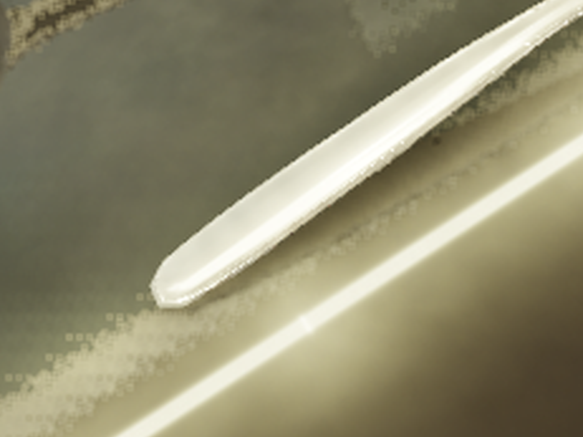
Q: Has the silver fork at pixel (415, 112) got more than 80 mm of space between it and the camera?
A: Yes.
Q: Is pixel (432, 56) nearer the camera than pixel (495, 223), or is it the reverse?
A: Pixel (495, 223).
Q: Judging by depth only, is pixel (261, 215) nearer to the viewer than pixel (41, 132)?
A: Yes.
Q: Camera-to-pixel (251, 299) range?
A: 164 mm.
Q: What distance is pixel (389, 314) from the camera at?
A: 154 mm.
Q: Depth to pixel (233, 226), please.
A: 169 mm.
